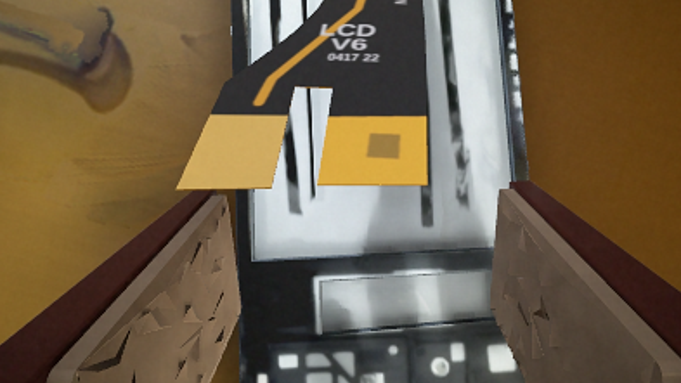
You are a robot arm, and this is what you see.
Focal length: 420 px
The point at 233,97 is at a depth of 62 millimeters.
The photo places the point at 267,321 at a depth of 106 millimeters.
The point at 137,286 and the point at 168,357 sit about 10 millimeters from each other.
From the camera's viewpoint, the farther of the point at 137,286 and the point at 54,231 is the point at 54,231.
